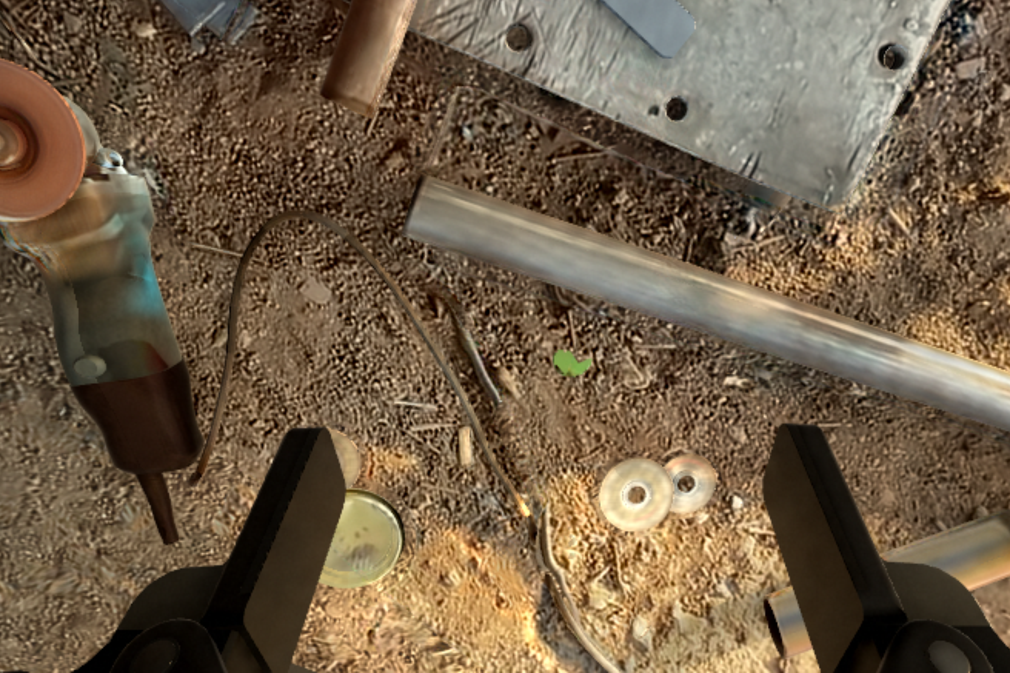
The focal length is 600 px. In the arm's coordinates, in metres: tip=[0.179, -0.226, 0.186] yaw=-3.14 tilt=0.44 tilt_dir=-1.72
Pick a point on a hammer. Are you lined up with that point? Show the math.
Hammer: pixel (373, 51)
Where the gripper would land: (525, 260)
Gap right in the image ≈ -0.086 m
Gap up in the image ≈ 0.124 m
Image right, in the arm's axes = (cos(yaw), sin(yaw)) = (cos(-3.14), sin(-3.14)) = (-1.000, -0.002)
Image up, in the arm's axes = (-sin(yaw), cos(yaw)) = (0.002, -1.000)
Move = gap right × image right + gap up × image up = -0.086 × (-1.000, -0.002) + 0.124 × (0.002, -1.000) = (0.086, -0.124) m
New position = tip + move = (0.179, -0.226) + (0.086, -0.124) = (0.265, -0.350) m
Distance to move = √(0.086² + (-0.124)²) = 0.151 m
Lined up (within 0.02 m)? 0.151 ≥ 0.02, so no
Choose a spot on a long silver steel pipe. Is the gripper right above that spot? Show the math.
Long silver steel pipe: pixel (667, 288)
Where the gripper would land: (525, 260)
Gap right in the image ≈ 0.099 m
Gap up in the image ≈ -0.021 m
Image right, in the arm's axes = (cos(yaw), sin(yaw)) = (cos(-3.14), sin(-3.14)) = (-1.000, -0.002)
Image up, in the arm's axes = (-sin(yaw), cos(yaw)) = (0.002, -1.000)
Move = gap right × image right + gap up × image up = 0.099 × (-1.000, -0.002) + (-0.021) × (0.002, -1.000) = (-0.099, 0.021) m
New position = tip + move = (0.179, -0.226) + (-0.099, 0.021) = (0.080, -0.205) m
Distance to move = √((-0.099)² + 0.021²) = 0.101 m
Lined up (within 0.02 m)? 0.101 ≥ 0.02, so no
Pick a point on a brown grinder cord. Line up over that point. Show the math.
Brown grinder cord: pixel (471, 416)
Where the gripper would land: (525, 260)
Gap right in the image ≈ -0.041 m
Gap up in the image ≈ -0.121 m
Image right, in the arm's axes = (cos(yaw), sin(yaw)) = (cos(-3.14), sin(-3.14)) = (-1.000, -0.002)
Image up, in the arm's axes = (-sin(yaw), cos(yaw)) = (0.002, -1.000)
Move = gap right × image right + gap up × image up = -0.041 × (-1.000, -0.002) + (-0.121) × (0.002, -1.000) = (0.041, 0.121) m
New position = tip + move = (0.179, -0.226) + (0.041, 0.121) = (0.220, -0.105) m
Distance to move = √(0.041² + 0.121²) = 0.128 m
Lined up to begin with (within 0.02 m)? 0.128 ≥ 0.02, so no
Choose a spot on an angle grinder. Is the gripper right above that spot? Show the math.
Angle grinder: pixel (25, 184)
Where the gripper would land: (525, 260)
Gap right in the image ≈ -0.293 m
Gap up in the image ≈ 0.050 m
Image right, in the arm's axes = (cos(yaw), sin(yaw)) = (cos(-3.14), sin(-3.14)) = (-1.000, -0.002)
Image up, in the arm's axes = (-sin(yaw), cos(yaw)) = (0.002, -1.000)
Move = gap right × image right + gap up × image up = -0.293 × (-1.000, -0.002) + 0.050 × (0.002, -1.000) = (0.293, -0.049) m
New position = tip + move = (0.179, -0.226) + (0.293, -0.049) = (0.472, -0.275) m
Distance to move = √(0.293² + (-0.049)²) = 0.297 m
Lined up (within 0.02 m)? 0.297 ≥ 0.02, so no
